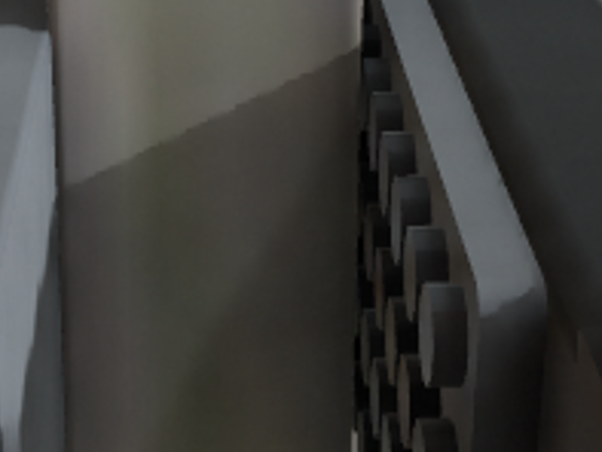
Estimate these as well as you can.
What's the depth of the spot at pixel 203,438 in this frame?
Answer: ~7.6 centimeters
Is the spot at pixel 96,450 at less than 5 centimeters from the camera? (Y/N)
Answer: N
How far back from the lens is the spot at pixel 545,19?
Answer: ~6.8 centimeters
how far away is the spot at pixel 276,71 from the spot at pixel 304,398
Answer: ~1.5 centimeters
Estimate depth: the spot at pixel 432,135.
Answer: ~5.9 centimeters
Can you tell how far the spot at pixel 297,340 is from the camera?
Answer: ~7.4 centimeters
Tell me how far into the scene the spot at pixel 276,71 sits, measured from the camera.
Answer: ~7.0 centimeters
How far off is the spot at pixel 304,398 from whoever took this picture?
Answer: ~7.5 centimeters
